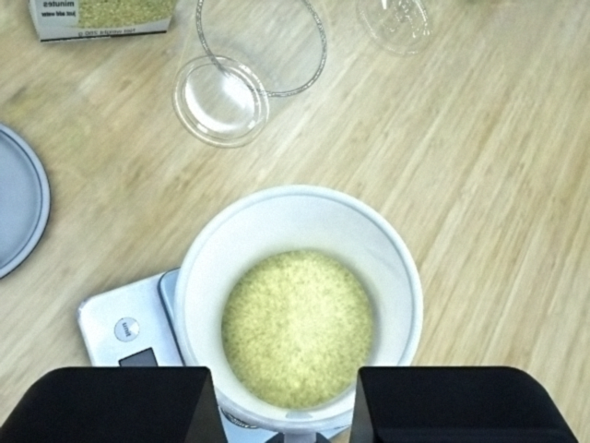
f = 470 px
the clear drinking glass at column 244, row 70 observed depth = 38.8 centimetres
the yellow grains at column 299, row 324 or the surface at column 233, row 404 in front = the surface at column 233, row 404
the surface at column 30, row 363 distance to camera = 29.3 centimetres
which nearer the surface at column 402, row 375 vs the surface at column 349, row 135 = the surface at column 402, row 375
